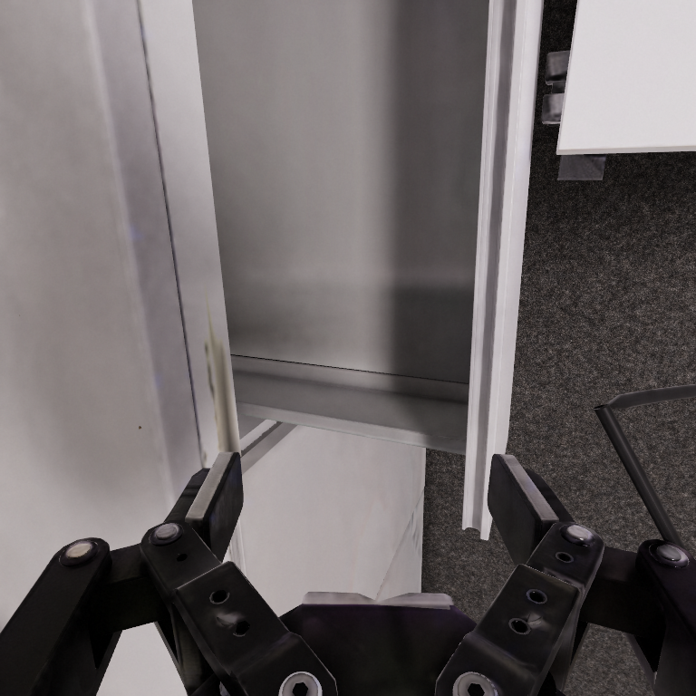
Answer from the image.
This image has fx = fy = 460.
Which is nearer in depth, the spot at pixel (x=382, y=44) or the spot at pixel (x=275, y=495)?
The spot at pixel (x=382, y=44).
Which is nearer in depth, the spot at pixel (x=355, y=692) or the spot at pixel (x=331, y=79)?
The spot at pixel (x=355, y=692).
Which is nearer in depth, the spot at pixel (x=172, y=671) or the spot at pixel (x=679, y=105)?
The spot at pixel (x=679, y=105).
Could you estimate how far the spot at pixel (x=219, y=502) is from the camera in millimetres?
Roughly 130 millimetres.
